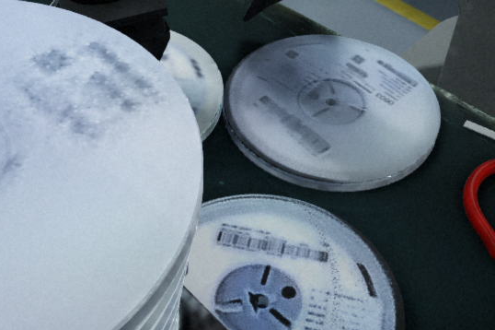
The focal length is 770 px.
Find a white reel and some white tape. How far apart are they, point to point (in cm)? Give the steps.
White reel: at (286, 86), depth ≈ 64.2 cm
White tape: at (490, 135), depth ≈ 61.8 cm
Offset across the image ≈ 16.7 cm
Depth offset = 64.2 - 61.8 = 2.4 cm
Distance = √(offset across the image² + depth offset²) = √(16.7² + 2.4²) = 16.9 cm
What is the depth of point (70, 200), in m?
0.231
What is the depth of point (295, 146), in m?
0.595
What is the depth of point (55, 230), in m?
0.223
